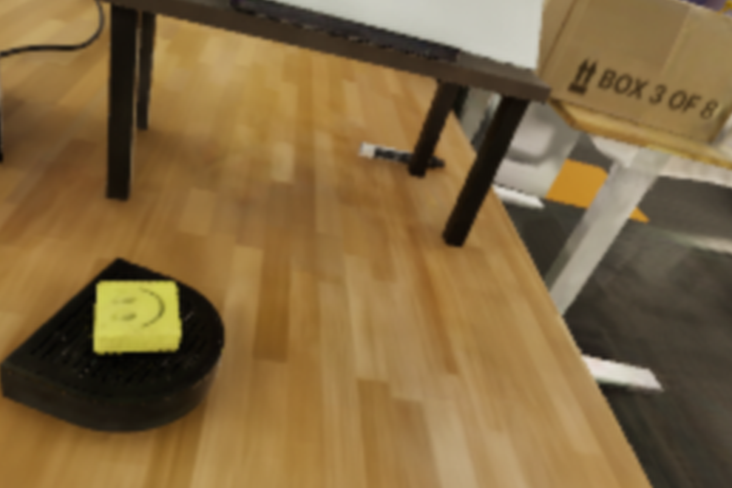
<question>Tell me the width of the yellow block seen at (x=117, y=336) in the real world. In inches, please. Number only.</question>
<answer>1.9</answer>
